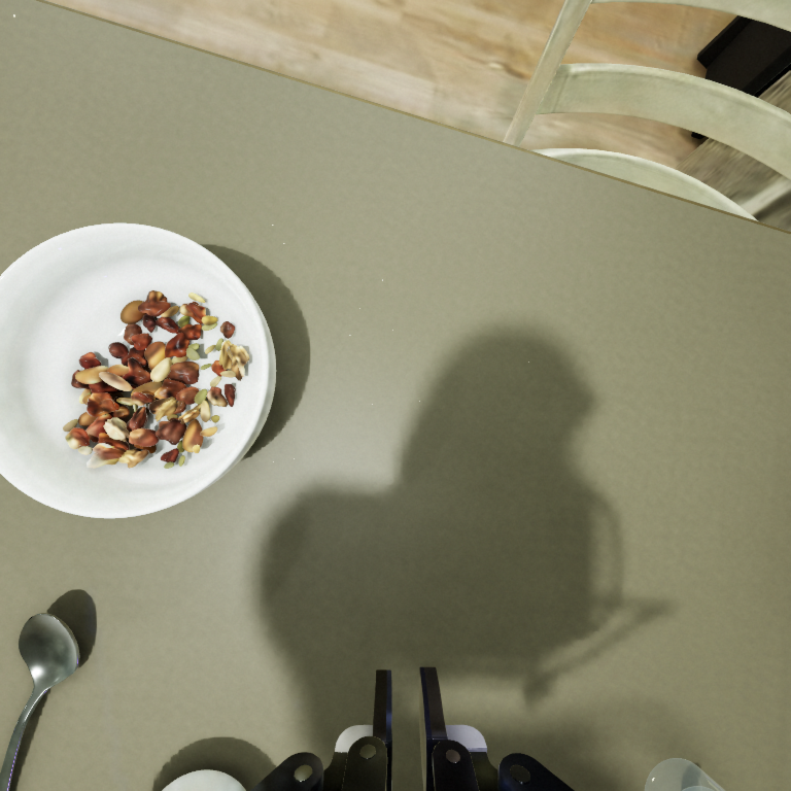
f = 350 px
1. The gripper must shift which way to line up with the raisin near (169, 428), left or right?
left
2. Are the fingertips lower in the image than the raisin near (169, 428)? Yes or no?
yes
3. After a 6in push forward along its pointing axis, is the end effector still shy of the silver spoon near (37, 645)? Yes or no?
no
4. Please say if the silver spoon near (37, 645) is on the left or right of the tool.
left
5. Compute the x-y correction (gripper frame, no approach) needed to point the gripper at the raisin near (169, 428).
left: 6.1in, then up: 4.4in
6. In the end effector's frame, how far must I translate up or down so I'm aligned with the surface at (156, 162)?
up: 12.5in
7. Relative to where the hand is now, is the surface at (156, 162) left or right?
left
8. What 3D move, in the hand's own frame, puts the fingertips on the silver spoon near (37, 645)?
left: 9.9in, then down: 1.4in, then forward: 3.9in
